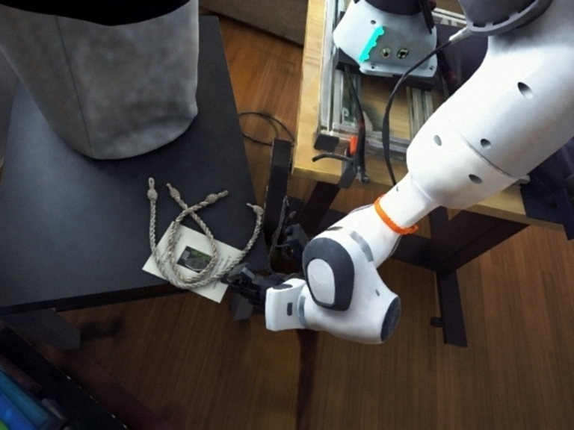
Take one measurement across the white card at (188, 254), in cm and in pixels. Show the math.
Actual size ≈ 10.0 cm
Edge pixels: (181, 273), (198, 232)
Size in the image = √((198 − 181)² + (273 − 232)²) = 44 px
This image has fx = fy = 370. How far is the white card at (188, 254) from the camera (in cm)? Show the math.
Depth = focal length × actual size ÷ size in the image = 370 × 10.0 ÷ 44 = 84.1 cm
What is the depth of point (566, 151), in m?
0.812
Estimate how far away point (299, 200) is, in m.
1.397
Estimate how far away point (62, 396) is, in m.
0.943
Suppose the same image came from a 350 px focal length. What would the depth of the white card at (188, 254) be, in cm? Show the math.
Depth = focal length × actual size ÷ size in the image = 350 × 10.0 ÷ 44 = 79.5 cm
